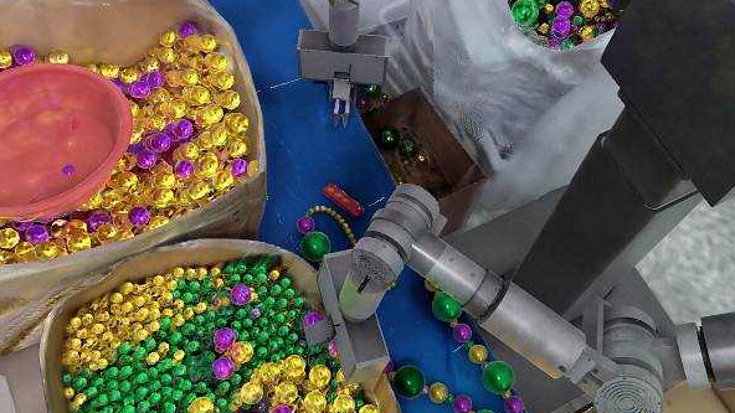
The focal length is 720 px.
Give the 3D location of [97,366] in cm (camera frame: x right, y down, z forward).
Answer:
(-36.1, 21.4, 98.9)

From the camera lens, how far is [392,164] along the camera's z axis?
6.109 feet

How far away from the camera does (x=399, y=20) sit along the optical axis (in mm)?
2041

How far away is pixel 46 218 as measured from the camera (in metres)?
1.063

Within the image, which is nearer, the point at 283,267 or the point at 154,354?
the point at 154,354

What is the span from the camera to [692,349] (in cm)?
77.3

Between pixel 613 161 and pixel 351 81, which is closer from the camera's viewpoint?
pixel 613 161

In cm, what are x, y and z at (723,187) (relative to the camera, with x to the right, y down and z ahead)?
(46.4, -2.4, 91.2)

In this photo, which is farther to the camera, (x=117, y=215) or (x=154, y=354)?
(x=117, y=215)

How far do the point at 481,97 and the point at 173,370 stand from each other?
781mm

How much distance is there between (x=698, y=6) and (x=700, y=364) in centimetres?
41.3

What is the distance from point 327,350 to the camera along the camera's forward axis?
106.8cm

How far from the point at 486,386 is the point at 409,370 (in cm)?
12.3

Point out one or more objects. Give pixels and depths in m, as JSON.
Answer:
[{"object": "red container", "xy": [32, 107], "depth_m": 1.148}, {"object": "brown box", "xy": [456, 158], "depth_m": 1.745}]

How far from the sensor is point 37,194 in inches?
43.32

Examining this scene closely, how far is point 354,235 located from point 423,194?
464 mm

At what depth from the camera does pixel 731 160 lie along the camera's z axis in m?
0.877

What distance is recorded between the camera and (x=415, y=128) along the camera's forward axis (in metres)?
1.889
